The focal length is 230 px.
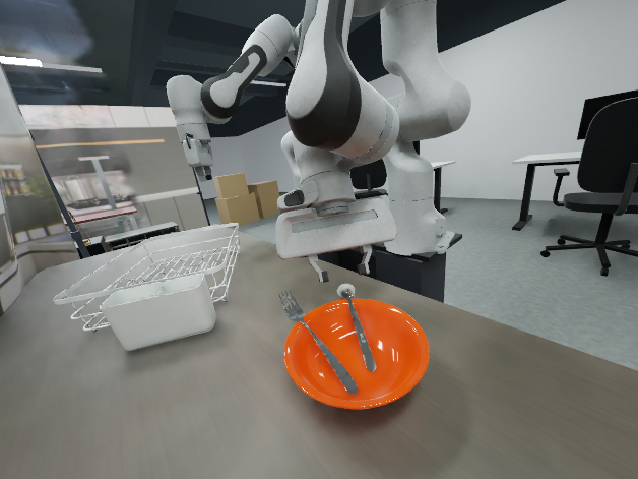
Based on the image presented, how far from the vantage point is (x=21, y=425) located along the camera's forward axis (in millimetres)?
301

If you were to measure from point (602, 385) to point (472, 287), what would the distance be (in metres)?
1.664

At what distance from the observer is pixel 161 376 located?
347 millimetres

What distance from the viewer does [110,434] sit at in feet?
0.903

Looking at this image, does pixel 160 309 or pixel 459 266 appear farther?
pixel 459 266

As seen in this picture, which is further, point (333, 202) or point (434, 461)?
point (333, 202)

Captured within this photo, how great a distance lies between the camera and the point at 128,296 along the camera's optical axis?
420mm

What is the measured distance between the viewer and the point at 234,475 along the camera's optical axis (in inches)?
8.80

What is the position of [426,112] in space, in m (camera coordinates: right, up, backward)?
(0.222, 0.262, -0.484)

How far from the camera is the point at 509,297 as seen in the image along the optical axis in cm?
154.3

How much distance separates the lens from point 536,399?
0.829ft

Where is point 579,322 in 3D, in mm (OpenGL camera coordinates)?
(1416, -453, -1272)

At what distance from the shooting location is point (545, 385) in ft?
0.868

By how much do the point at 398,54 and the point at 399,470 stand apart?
65.9cm

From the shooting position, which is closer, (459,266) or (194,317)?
(194,317)

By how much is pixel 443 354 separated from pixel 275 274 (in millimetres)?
421

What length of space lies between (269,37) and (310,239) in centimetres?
73.9

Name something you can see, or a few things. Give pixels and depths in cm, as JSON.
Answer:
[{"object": "silver utensil", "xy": [347, 380], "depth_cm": 27.7}, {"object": "white cutlery holder", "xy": [170, 316], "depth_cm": 39.9}, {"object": "silver spoon", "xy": [349, 289], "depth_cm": 39.5}, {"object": "white wire dish rack", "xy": [71, 300], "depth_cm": 41.2}]
